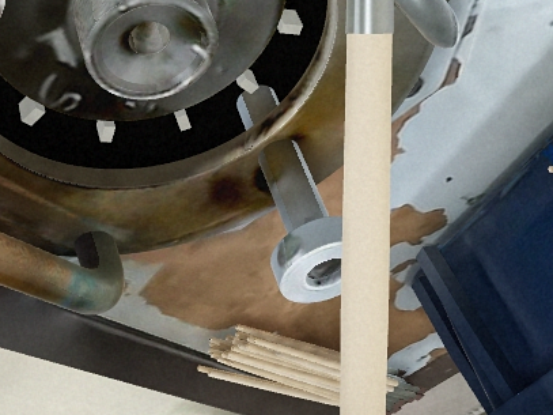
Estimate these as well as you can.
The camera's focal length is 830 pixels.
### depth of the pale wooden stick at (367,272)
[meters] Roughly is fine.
0.09m.

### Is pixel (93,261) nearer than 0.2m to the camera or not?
No.

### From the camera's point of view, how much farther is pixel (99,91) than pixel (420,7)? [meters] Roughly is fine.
0.08m.

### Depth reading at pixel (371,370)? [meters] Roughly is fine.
0.09m.

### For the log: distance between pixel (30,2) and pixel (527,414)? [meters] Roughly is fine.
0.32m.

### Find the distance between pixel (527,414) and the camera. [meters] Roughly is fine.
0.43m.

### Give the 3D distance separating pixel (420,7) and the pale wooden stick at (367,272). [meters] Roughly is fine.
0.17m.

